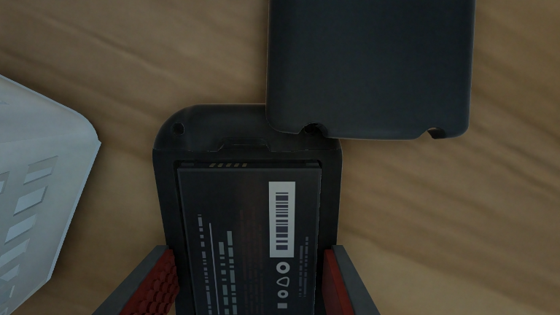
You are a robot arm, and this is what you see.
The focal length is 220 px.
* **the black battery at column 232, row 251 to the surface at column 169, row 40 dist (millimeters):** 86
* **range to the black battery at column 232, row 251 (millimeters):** 86
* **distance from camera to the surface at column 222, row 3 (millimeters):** 80
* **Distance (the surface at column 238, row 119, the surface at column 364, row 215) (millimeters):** 75
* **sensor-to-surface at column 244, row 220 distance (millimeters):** 83
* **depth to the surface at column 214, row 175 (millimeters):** 78
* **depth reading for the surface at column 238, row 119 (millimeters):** 69
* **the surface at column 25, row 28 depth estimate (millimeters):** 82
